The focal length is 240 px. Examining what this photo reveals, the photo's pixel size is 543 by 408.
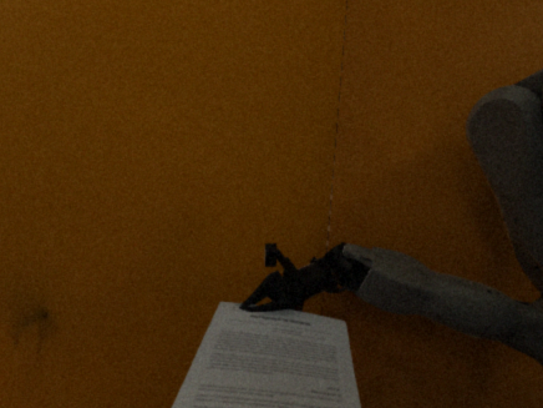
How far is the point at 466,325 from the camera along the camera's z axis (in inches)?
13.99

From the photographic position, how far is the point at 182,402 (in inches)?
9.97

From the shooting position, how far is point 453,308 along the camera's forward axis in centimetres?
36.0

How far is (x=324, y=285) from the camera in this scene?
16.18 inches

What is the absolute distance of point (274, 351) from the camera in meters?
0.311

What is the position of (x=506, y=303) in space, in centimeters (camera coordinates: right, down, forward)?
(43.2, 18.2, 34.6)

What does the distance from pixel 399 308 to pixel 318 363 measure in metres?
0.213

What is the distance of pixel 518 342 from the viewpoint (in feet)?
1.093

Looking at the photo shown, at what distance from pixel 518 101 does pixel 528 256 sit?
281mm

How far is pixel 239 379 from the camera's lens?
274 millimetres

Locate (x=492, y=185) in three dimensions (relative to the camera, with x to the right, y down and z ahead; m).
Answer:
(0.436, -0.032, 0.406)

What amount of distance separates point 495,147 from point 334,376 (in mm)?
472

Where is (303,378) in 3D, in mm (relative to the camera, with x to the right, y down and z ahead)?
(47, 224, 276)

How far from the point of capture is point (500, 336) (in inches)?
13.39

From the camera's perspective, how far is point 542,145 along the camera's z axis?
0.332 metres
